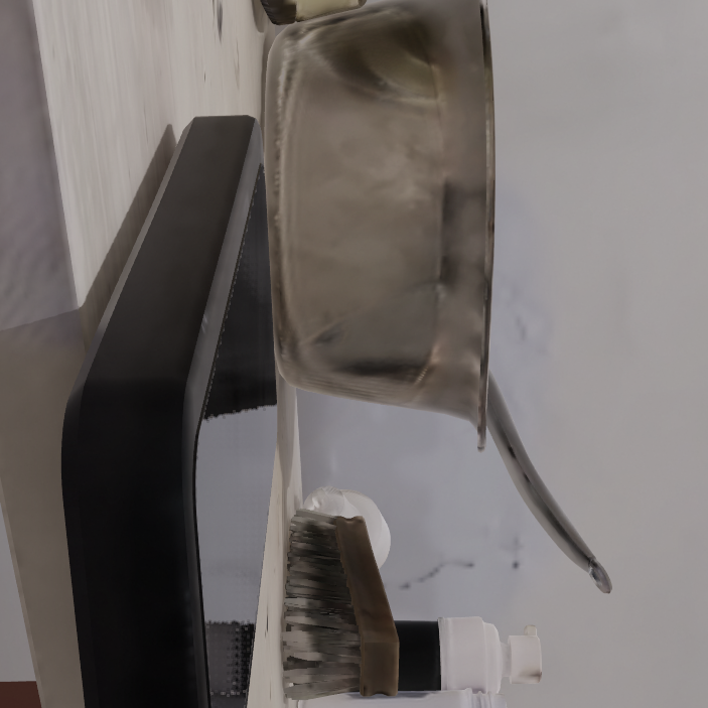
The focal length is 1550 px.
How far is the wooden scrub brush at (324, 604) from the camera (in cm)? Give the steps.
Physical size ≈ 4.6 cm
Opposite edges: (284, 604), (388, 604)
Size in pixels = 388 − 284 = 104 px
Distance = focal length × physical size ÷ size in pixels = 1550 × 4.6 ÷ 104 = 68.6 cm
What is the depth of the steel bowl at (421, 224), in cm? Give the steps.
Physical size ≈ 16.8 cm
Opposite edges: (380, 1), (380, 403)
Size in pixels = 403 − 1 = 402 px
Distance = focal length × physical size ÷ size in pixels = 1550 × 16.8 ÷ 402 = 64.8 cm
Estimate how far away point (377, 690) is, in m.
0.671
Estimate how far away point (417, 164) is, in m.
0.598
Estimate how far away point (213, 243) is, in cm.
25.0
